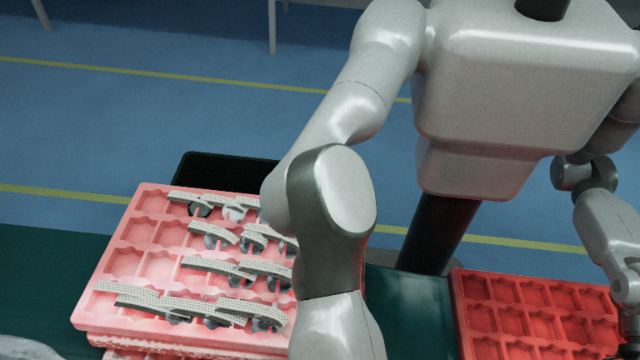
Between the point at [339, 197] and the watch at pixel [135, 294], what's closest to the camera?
the point at [339, 197]
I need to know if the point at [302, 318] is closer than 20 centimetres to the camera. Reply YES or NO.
NO
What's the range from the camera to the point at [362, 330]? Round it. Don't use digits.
forty-one centimetres
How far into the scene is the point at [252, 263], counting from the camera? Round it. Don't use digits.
eighty-two centimetres
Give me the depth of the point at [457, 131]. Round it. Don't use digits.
seventy centimetres
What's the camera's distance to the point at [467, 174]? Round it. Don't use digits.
eighty centimetres
